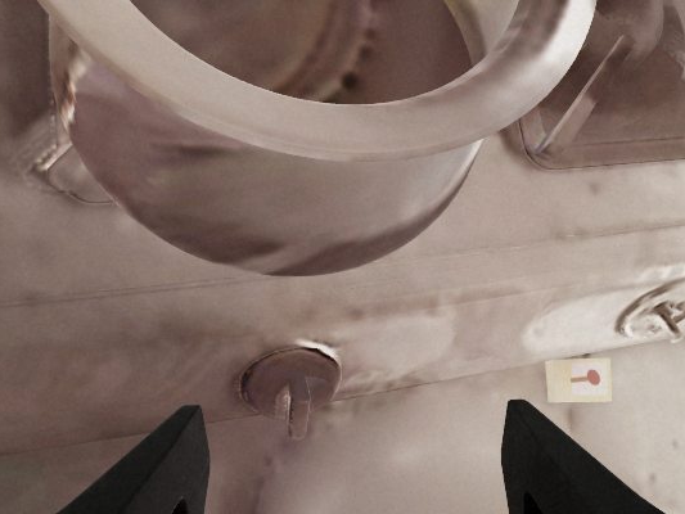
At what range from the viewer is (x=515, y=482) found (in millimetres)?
100

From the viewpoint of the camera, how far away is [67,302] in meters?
0.274

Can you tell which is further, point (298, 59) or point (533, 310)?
point (533, 310)

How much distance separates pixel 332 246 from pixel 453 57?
11.7 centimetres

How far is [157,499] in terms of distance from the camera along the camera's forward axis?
84mm

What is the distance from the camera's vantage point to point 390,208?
213 mm

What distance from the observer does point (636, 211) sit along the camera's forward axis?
1.127 ft

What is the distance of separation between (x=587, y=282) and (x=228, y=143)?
0.765ft

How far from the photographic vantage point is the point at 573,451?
0.275ft

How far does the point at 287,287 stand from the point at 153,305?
6.0cm

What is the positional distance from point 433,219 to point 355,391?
0.139m

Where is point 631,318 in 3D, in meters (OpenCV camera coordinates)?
(0.172, 0.036, 0.369)

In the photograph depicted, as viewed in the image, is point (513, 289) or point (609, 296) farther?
point (609, 296)

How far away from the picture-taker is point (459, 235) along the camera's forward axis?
12.54 inches

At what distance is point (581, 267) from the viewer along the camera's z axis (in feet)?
1.082

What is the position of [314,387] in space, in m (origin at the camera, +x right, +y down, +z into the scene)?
(-0.014, 0.065, 0.313)

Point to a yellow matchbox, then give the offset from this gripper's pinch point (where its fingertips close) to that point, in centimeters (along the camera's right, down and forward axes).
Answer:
(586,378), offset (17.5, 5.8, 34.1)

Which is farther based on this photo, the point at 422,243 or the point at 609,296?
the point at 609,296
